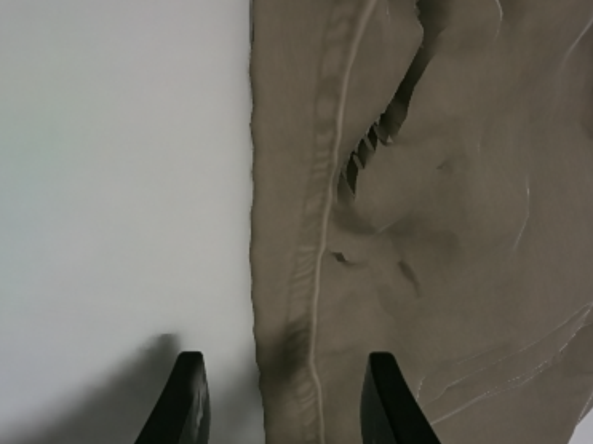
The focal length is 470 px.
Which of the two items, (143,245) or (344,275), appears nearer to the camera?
(143,245)

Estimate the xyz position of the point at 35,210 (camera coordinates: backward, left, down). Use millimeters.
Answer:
(-89, 51, -2)

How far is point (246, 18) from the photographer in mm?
92

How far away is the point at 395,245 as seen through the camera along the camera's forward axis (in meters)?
0.148

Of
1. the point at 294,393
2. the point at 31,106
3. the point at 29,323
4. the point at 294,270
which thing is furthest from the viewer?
the point at 294,393

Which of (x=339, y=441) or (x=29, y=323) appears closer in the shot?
(x=29, y=323)

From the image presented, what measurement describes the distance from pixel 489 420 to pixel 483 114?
0.207m

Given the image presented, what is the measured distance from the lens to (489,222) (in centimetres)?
14.1

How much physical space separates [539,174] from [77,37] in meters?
0.144

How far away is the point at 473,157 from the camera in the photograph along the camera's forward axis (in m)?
0.125

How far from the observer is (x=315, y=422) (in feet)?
0.532

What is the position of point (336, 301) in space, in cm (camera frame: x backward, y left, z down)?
(-14.3, -1.2, 2.4)

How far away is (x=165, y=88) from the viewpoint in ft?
0.297

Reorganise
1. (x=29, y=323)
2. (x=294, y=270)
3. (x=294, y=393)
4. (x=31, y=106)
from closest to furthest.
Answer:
(x=31, y=106)
(x=29, y=323)
(x=294, y=270)
(x=294, y=393)

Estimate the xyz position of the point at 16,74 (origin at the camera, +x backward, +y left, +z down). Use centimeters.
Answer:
(-7.7, 4.7, -2.5)

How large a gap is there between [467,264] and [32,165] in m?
0.125

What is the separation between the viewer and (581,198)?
6.97 inches

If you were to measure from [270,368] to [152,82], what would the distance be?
0.308ft

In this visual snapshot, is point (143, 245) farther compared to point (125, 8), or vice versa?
point (143, 245)

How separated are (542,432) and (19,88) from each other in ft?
1.053

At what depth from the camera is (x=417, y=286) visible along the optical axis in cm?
15.6

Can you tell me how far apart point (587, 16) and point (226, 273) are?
112mm

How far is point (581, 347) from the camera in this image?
10.12 inches
